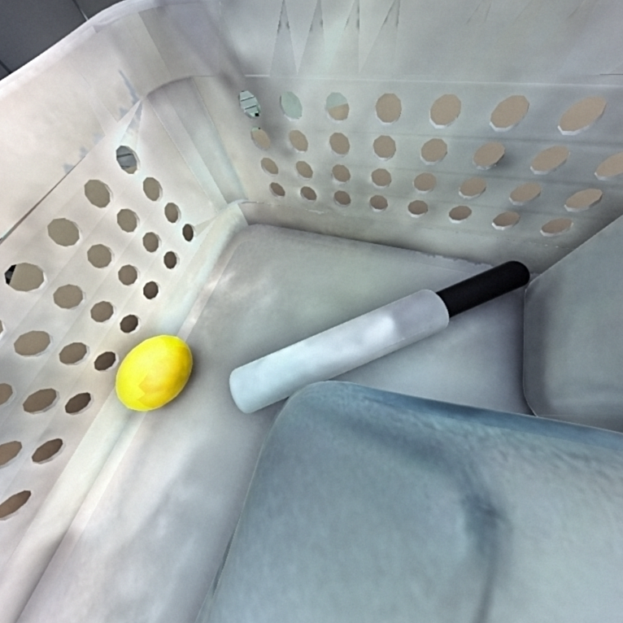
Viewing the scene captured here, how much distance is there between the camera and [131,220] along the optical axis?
0.136m

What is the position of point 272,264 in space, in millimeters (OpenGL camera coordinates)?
(-18, 21, -107)

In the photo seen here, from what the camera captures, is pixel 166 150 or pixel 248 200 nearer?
pixel 166 150

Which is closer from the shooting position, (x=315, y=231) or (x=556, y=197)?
(x=556, y=197)

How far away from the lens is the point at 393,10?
4.9 centimetres

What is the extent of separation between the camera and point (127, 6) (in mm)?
61

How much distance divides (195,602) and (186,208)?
0.123 metres

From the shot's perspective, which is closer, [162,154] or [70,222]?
[162,154]

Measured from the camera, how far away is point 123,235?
7.4 centimetres

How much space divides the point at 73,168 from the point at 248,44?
5.4 centimetres

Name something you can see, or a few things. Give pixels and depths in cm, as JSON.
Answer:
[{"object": "black-tipped white marker", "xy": [420, 313], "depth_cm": 7.4}, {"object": "small yellow ovoid", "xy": [139, 381], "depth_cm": 7.0}]

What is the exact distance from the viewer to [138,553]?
2.83 inches

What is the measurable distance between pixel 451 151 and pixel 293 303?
69mm

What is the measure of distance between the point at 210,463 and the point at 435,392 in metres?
0.078

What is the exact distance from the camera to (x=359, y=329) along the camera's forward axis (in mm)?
74

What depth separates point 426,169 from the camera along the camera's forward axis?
7.2 cm

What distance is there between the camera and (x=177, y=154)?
0.276 ft

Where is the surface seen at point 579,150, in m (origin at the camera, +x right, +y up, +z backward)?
(0.064, 0.038, -0.057)
